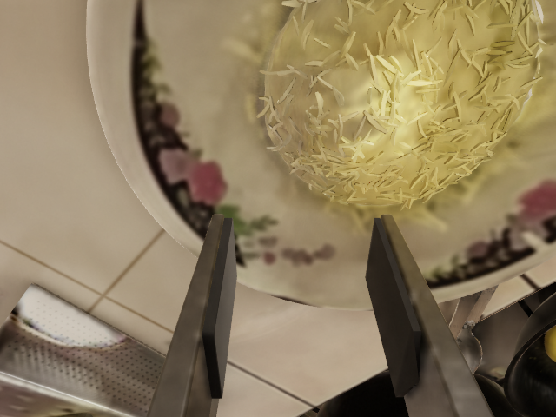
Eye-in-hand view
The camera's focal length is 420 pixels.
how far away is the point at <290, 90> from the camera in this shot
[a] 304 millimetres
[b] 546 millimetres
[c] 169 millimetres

c

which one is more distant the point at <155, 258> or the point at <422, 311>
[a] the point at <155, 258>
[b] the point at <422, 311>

a

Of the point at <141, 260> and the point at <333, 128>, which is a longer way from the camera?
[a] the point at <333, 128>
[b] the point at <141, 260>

b

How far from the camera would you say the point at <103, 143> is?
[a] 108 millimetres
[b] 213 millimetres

b

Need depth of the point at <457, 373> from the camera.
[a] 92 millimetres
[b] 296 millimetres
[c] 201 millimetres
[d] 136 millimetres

a

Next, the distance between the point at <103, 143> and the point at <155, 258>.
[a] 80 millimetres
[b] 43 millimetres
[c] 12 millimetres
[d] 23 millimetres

a

